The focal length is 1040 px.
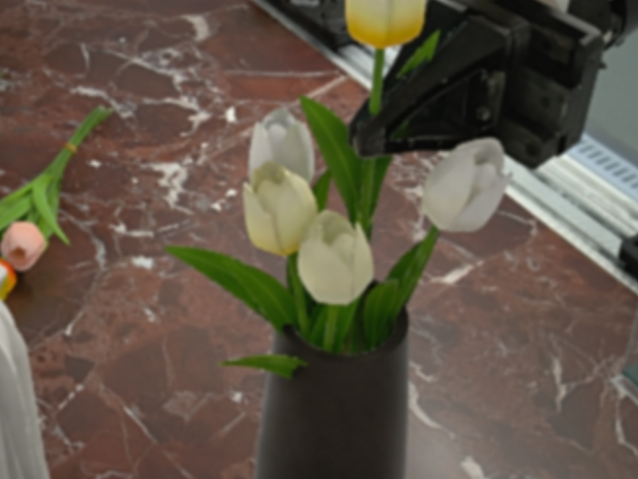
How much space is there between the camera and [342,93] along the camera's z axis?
1.11m

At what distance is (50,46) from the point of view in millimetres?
1168

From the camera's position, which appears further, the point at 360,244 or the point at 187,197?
the point at 187,197

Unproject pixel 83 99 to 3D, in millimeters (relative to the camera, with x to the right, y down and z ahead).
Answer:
(-251, -150, 1085)

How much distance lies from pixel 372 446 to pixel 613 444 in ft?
0.91

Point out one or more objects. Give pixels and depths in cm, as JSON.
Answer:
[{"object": "white tulip", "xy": [462, 177], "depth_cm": 46.0}, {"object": "cream tulip", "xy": [370, 10], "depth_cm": 40.8}, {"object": "flowers", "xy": [16, 218], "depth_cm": 84.8}]

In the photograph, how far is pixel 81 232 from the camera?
0.92 meters

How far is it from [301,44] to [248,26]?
7.4 centimetres

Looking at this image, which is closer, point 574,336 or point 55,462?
point 55,462

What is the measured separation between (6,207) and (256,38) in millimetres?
428

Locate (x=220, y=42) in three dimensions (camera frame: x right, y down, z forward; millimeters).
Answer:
(-113, -228, 1187)

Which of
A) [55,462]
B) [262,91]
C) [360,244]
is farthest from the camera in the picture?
[262,91]

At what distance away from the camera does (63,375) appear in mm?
789

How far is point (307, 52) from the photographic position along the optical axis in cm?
117.6

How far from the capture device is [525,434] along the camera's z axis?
0.77 m

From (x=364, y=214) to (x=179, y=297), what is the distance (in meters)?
0.39

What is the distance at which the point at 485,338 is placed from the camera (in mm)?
844

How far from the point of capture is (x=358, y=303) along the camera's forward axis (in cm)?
54.7
